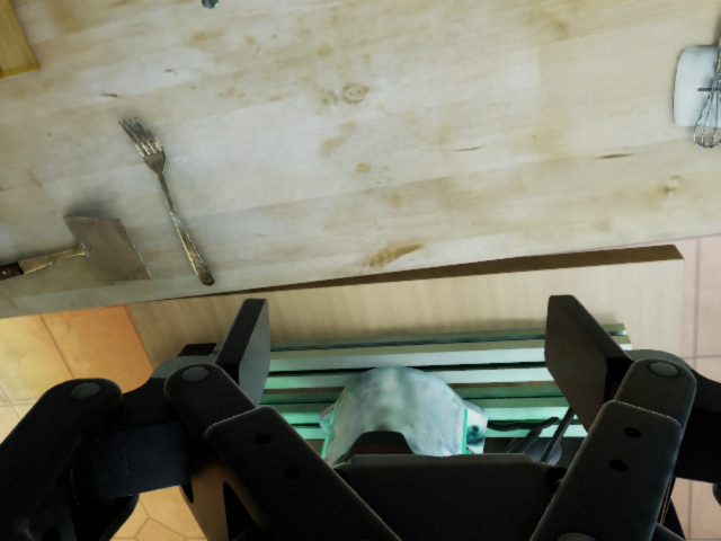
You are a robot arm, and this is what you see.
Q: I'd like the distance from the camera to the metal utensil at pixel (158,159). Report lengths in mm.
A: 594 mm
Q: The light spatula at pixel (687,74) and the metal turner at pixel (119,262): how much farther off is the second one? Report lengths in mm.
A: 151 mm
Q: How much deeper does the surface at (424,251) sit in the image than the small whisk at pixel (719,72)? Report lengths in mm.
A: 131 mm
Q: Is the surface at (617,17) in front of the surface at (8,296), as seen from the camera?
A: yes
